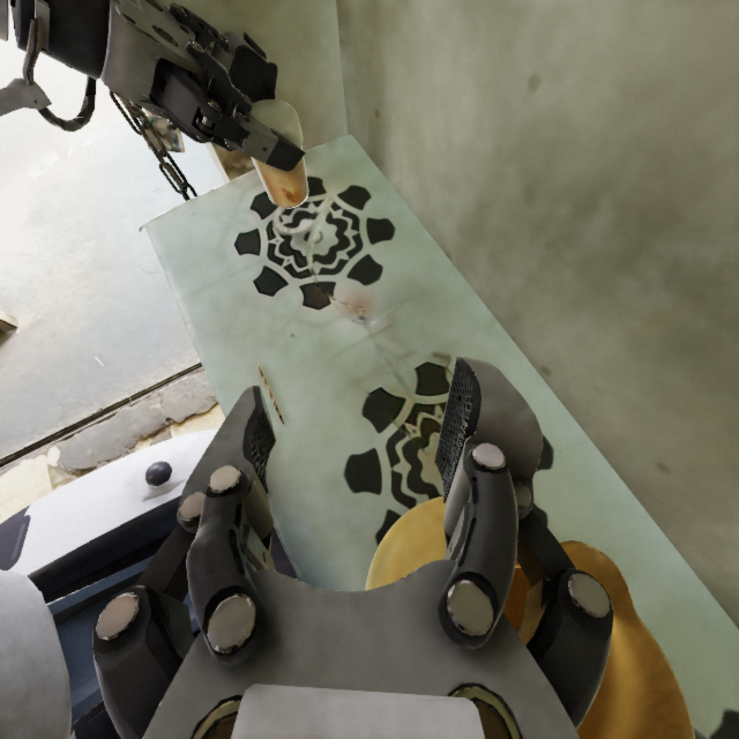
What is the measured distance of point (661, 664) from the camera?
0.11 metres

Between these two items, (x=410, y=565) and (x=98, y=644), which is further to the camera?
(x=410, y=565)

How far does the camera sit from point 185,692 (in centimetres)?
5.1

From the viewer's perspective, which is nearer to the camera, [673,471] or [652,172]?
[652,172]

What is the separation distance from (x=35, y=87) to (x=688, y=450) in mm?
427

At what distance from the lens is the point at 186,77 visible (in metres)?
0.18

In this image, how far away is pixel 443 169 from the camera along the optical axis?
25.8 centimetres

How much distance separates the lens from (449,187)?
26.3 cm

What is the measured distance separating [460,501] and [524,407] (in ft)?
0.11

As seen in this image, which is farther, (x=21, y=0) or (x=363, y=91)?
(x=363, y=91)

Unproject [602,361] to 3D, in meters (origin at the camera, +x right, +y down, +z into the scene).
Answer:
(0.161, -0.005, 0.209)

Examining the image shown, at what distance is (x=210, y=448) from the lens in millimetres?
96

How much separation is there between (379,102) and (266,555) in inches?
14.86

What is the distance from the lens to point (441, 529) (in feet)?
0.52

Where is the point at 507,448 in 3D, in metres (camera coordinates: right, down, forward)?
(0.038, 0.022, 0.084)

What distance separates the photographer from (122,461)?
65.1cm

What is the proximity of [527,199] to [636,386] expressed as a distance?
0.14 m
